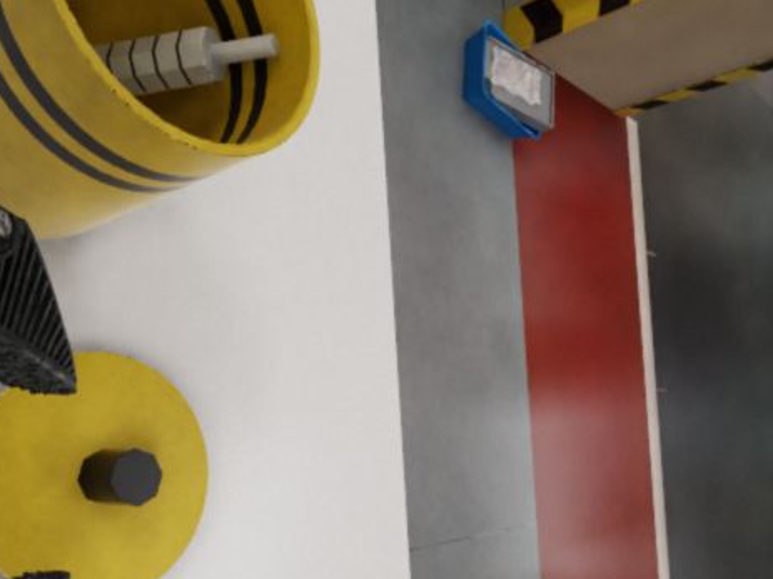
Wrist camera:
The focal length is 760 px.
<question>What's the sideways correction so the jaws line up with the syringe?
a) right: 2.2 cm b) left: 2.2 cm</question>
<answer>a</answer>
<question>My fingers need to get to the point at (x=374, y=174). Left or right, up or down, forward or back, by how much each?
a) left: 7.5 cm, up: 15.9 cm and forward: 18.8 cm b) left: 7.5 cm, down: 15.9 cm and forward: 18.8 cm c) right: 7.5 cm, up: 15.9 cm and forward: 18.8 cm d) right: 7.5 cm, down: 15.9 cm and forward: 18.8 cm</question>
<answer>c</answer>
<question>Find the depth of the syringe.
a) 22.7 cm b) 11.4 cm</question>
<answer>a</answer>
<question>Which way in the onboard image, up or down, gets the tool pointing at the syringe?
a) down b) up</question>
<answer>b</answer>
